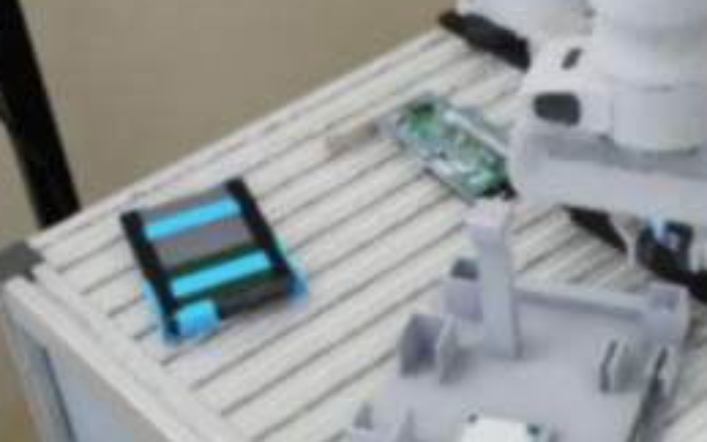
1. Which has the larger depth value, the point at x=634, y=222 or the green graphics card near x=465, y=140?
The green graphics card near x=465, y=140.
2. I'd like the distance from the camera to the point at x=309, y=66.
8.5 feet.
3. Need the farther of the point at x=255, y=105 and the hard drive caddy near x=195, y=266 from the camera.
The point at x=255, y=105.
